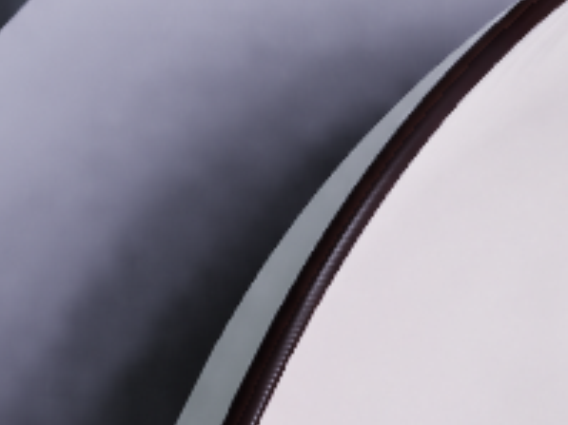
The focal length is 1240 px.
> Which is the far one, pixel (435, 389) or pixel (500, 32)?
pixel (435, 389)
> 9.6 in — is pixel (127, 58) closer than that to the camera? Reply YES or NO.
YES
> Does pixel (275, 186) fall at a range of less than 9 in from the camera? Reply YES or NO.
YES
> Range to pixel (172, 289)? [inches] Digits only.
4.7
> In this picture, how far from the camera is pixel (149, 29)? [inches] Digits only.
4.5
